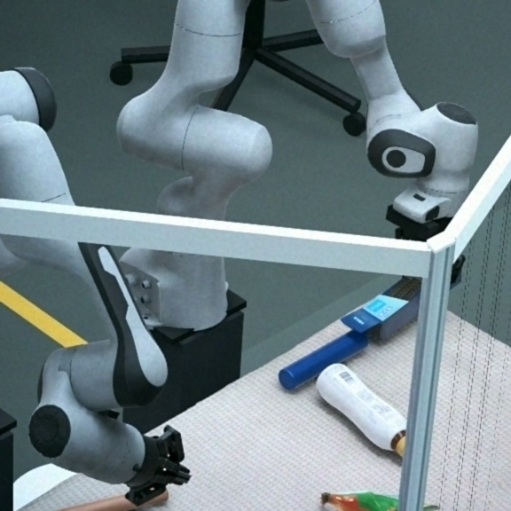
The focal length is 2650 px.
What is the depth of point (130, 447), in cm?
371.2
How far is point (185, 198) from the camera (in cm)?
429.5
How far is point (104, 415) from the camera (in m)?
3.713
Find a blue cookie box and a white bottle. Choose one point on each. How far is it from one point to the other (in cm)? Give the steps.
Blue cookie box: pixel (379, 319), depth ≈ 439.7 cm
White bottle: pixel (368, 409), depth ≈ 420.5 cm
Gap in the image plane ≈ 13.8 cm
Depth gap = 439.7 - 420.5 = 19.2 cm
Total distance = √(gap in the image plane² + depth gap²) = √(13.8² + 19.2²) = 23.6 cm
